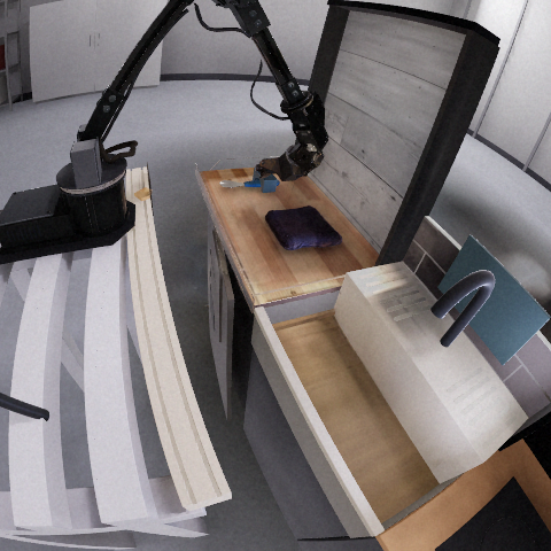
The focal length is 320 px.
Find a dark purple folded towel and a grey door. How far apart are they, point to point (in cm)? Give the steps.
Dark purple folded towel: pixel (299, 231), depth ≈ 53.3 cm
Grey door: pixel (222, 301), depth ≈ 51.2 cm
Gap in the image plane ≈ 16.9 cm
Depth gap = 53.3 − 51.2 = 2.1 cm
Total distance = √(gap in the image plane² + depth gap²) = √(16.9² + 2.1²) = 17.0 cm
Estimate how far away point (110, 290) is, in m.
0.312
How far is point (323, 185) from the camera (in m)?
0.693
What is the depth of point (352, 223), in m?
0.626
